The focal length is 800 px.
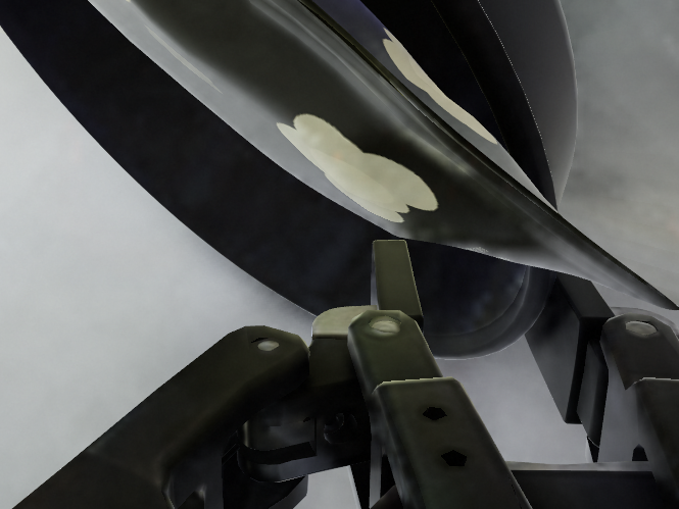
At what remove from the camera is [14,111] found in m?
0.379

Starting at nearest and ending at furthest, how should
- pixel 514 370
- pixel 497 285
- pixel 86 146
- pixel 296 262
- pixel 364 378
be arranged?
pixel 364 378 < pixel 497 285 < pixel 514 370 < pixel 296 262 < pixel 86 146

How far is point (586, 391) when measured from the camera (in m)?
0.136

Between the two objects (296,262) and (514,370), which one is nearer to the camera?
(514,370)

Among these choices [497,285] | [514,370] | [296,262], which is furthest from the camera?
[296,262]

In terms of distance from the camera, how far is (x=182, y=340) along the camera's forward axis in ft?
0.855

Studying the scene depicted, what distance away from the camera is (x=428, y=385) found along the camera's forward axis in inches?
4.09

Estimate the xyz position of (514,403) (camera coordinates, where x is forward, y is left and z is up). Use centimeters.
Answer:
(21.3, -4.7, -4.0)

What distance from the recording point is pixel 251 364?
11.6 cm

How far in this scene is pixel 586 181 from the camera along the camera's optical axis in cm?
20.3

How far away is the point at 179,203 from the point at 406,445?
18.1 cm

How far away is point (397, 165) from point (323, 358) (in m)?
0.059

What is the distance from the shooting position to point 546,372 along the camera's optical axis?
0.508ft

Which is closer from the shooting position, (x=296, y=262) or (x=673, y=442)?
(x=673, y=442)

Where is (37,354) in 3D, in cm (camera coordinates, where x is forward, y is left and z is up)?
(27.5, 10.3, -3.4)

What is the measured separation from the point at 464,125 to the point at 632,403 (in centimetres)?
5.3

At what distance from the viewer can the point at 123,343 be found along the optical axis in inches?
10.52

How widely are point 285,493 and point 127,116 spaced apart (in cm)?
16.4

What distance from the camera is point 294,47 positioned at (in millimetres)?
72

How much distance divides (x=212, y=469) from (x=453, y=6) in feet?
0.223

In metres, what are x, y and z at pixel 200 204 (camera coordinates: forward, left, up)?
(0.259, 0.045, 0.016)

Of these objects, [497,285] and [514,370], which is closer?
[497,285]

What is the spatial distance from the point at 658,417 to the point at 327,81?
2.36 inches
